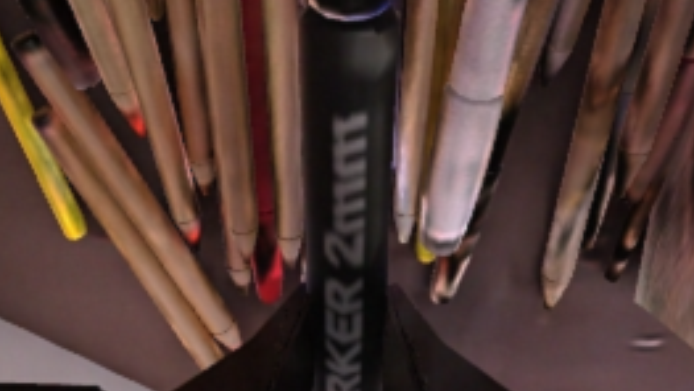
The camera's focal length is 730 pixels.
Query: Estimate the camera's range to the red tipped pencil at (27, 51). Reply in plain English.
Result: Estimated at 17.4 cm.
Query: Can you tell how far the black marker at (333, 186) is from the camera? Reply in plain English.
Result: It's roughly 11.8 cm from the lens.
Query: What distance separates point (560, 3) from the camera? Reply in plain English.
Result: Somewhere near 16.5 cm.
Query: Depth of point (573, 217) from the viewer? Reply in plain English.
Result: Approximately 20.2 cm.
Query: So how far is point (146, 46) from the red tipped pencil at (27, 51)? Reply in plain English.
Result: Around 3.1 cm, point to point.
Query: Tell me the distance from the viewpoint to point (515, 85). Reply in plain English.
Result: Somewhere near 17.5 cm.
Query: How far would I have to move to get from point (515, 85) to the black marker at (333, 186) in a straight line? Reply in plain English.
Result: Somewhere around 7.6 cm.
